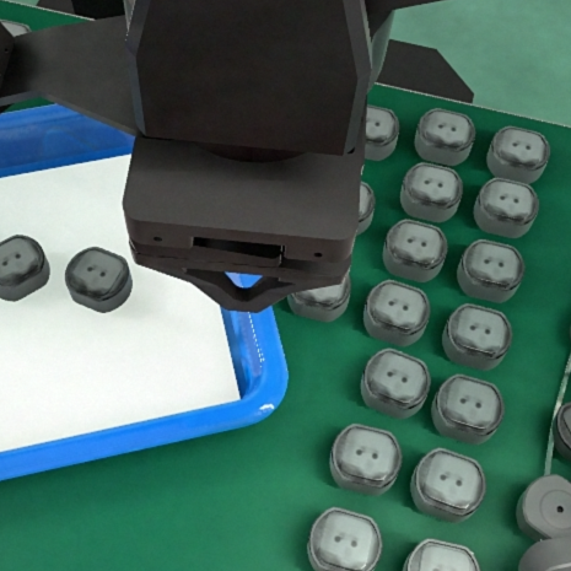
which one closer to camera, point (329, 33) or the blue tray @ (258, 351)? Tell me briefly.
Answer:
Point (329, 33), it seems.
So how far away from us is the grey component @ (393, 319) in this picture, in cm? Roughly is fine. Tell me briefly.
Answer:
37 cm.
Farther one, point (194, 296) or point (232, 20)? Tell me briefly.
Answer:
Point (194, 296).
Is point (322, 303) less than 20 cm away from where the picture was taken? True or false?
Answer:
false
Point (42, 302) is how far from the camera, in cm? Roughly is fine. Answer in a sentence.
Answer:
Point (42, 302) sits about 39 cm away.
